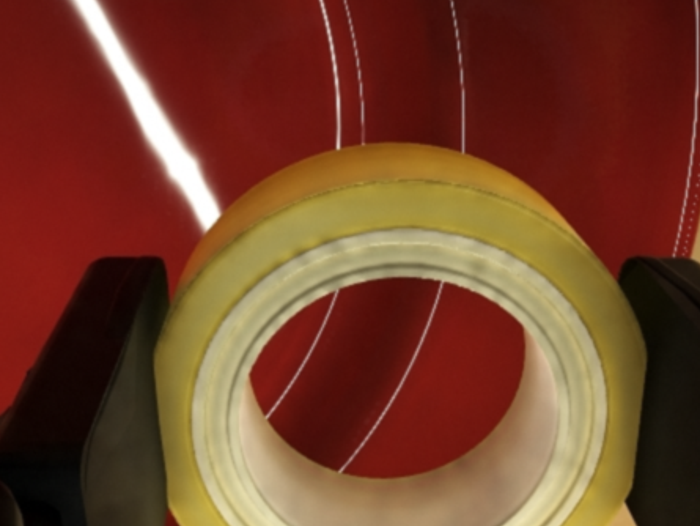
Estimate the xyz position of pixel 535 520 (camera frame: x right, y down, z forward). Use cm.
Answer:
(1.7, 2.4, 8.9)

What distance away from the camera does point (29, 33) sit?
144 mm

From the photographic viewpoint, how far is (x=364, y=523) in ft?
0.31

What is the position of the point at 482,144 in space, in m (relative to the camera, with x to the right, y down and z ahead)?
(0.019, -0.017, 0.142)

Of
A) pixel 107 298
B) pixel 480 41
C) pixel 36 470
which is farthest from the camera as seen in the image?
pixel 480 41

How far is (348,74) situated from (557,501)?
0.272 feet

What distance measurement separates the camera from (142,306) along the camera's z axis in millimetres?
78

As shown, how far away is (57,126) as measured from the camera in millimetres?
150

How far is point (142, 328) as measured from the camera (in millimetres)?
78

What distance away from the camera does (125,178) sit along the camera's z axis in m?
0.15

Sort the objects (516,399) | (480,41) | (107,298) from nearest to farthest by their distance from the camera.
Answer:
(107,298)
(516,399)
(480,41)

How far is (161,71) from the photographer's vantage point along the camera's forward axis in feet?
0.49

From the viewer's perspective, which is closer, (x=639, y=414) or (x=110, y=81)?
(x=639, y=414)

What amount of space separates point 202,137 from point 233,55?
1.4cm

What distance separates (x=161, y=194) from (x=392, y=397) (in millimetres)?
51

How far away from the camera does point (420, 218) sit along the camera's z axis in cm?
7.9

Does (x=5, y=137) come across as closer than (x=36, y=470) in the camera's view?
No

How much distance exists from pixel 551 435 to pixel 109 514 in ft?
0.14

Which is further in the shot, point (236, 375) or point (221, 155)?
point (221, 155)

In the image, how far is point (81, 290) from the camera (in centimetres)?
7.9

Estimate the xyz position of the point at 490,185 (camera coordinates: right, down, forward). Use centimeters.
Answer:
(1.2, -0.7, 8.1)

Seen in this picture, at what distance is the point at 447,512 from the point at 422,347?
6.1 centimetres

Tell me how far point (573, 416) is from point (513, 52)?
66mm
